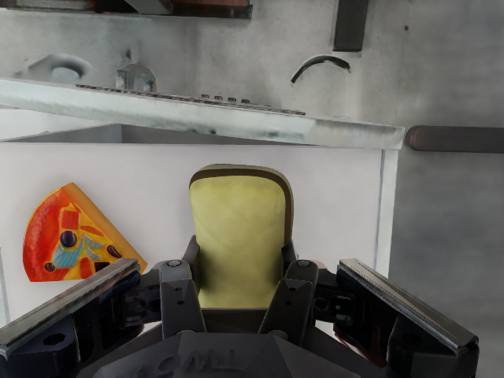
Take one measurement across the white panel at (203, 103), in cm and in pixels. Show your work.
Real span ~ 23.4 cm
Endpoints: (2, 77), (404, 129)
Apparent span = sqrt((404 - 2)**2 + (129 - 77)**2) = 405 px
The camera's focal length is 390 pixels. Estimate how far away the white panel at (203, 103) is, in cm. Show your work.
Distance = focal length * real span / apparent span = 390 * 23.4 / 405 = 22.5 cm
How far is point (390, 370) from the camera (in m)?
0.110
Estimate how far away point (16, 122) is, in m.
0.598
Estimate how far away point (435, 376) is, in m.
0.105
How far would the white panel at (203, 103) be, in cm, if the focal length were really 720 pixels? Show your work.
Distance = focal length * real span / apparent span = 720 * 23.4 / 405 = 41.6 cm
